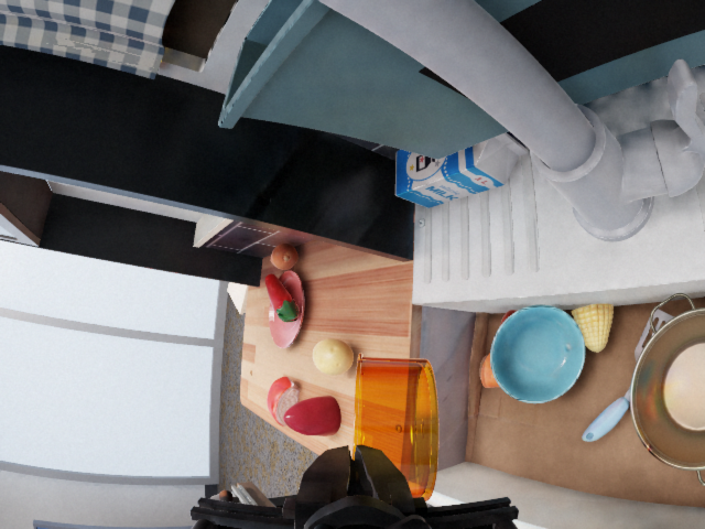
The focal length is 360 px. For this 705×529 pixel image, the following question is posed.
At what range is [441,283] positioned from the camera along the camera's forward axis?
0.260m

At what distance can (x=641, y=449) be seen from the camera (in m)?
0.174

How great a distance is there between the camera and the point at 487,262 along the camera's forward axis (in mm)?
228

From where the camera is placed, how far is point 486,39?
72 mm

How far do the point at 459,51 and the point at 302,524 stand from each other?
0.128 metres

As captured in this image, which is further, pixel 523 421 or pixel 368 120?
pixel 523 421

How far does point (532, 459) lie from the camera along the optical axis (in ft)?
0.811

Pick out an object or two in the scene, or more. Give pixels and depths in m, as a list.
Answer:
- tap spout (491, 55): 0.075 m
- dark red rounded toy (305, 417): 0.315 m
- yellow potato (334, 349): 0.312 m
- yellow corn (595, 328): 0.214 m
- blue bowl (522, 369): 0.256 m

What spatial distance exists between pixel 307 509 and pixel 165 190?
17.3cm

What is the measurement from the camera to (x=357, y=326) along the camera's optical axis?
1.095 ft

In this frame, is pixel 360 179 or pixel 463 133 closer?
pixel 463 133

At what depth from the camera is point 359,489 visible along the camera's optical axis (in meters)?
0.101

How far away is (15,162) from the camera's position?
0.423 feet

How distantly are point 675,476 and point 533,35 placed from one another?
0.909 ft

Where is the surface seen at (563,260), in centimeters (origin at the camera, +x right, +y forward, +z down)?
(12.1, 18.4, -0.2)

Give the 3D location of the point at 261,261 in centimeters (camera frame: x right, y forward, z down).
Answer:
(-14.4, 56.1, -0.4)

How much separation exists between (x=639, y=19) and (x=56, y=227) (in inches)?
22.94

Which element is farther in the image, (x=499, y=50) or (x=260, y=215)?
(x=260, y=215)
